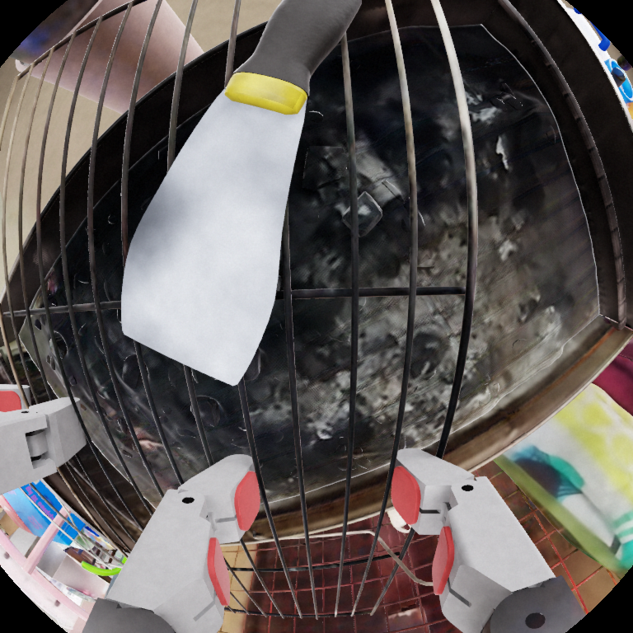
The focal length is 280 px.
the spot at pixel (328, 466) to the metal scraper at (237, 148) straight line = 263 millimetres
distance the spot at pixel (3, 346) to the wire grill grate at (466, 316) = 505 millimetres
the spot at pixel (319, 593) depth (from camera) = 594 millimetres
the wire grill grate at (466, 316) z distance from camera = 113 millimetres
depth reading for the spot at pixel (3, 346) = 202 millimetres
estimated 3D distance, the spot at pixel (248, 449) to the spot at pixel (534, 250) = 324 millimetres
